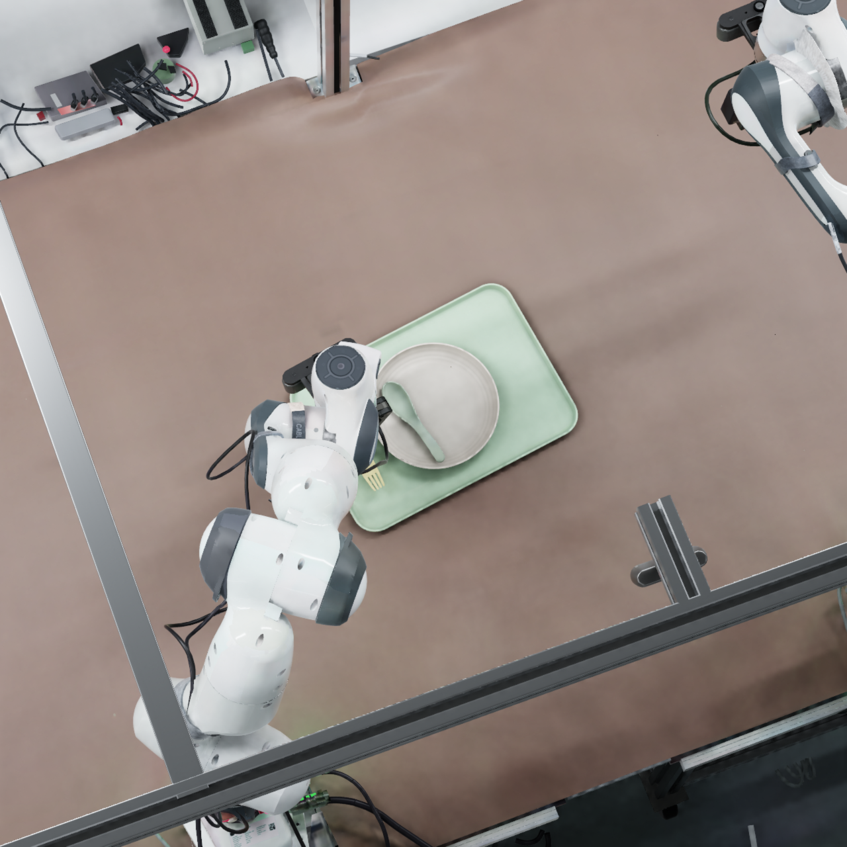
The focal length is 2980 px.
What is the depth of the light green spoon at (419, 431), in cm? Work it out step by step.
Actual span ≈ 14.7 cm
Edges: (386, 382), (439, 462)
Span in the image = sqrt((439 - 386)^2 + (462 - 382)^2) = 96 px
Depth = focal length * actual span / span in the image = 2980 * 14.7 / 96 = 456.3 cm
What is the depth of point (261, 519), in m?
3.794
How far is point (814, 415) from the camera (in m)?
4.521
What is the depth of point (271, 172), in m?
4.605
